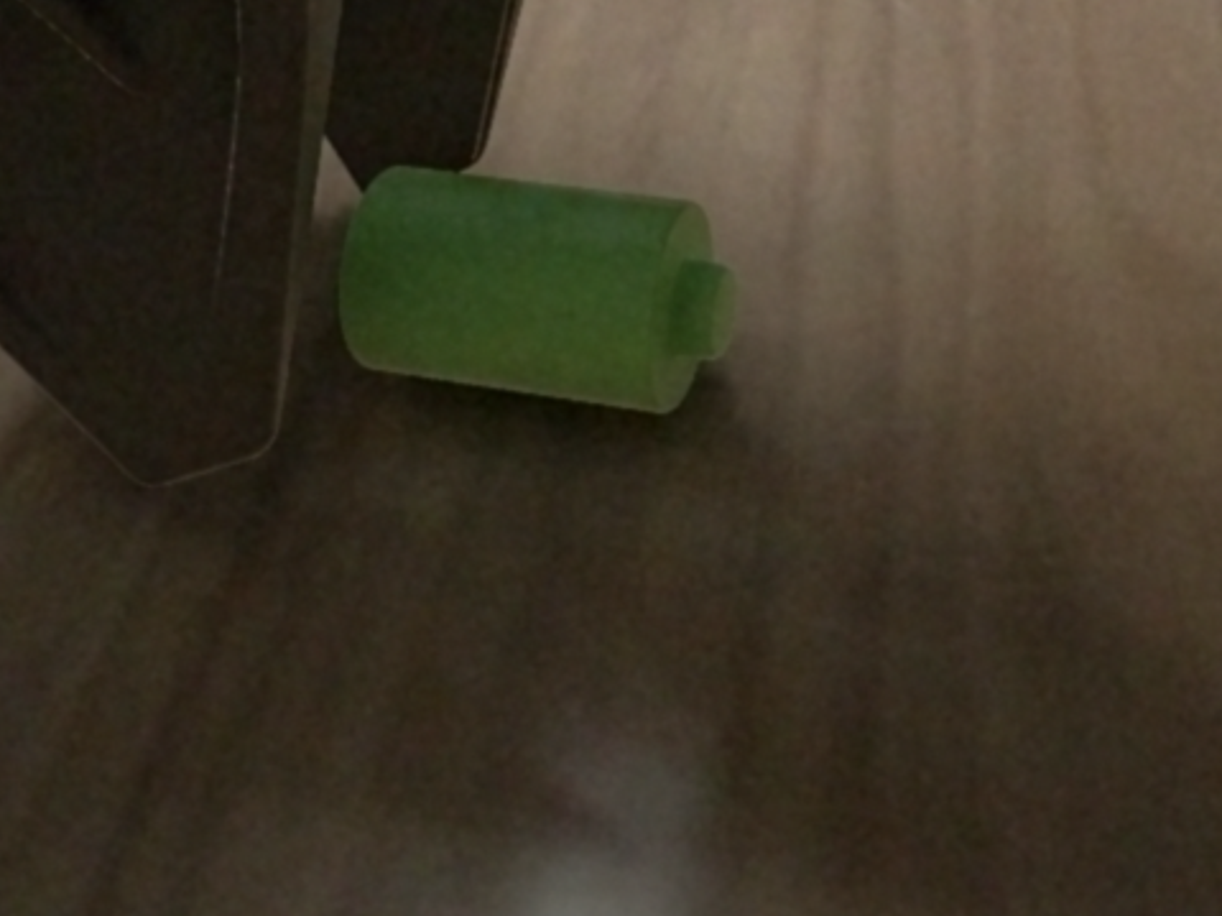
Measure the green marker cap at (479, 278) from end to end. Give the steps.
Real span: about 3.0 cm
Edges: (342, 259), (734, 315)
Span in the image = sqrt((734 - 342)^2 + (315 - 259)^2) = 396 px
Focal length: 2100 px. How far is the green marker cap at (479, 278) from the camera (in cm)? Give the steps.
Distance = focal length * real span / span in the image = 2100 * 3.0 / 396 = 15.9 cm
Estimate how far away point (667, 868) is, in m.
0.128
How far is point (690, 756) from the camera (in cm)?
13.6
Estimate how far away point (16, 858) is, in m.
0.129
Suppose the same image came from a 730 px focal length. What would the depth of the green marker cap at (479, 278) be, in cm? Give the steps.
Distance = focal length * real span / span in the image = 730 * 3.0 / 396 = 5.5 cm
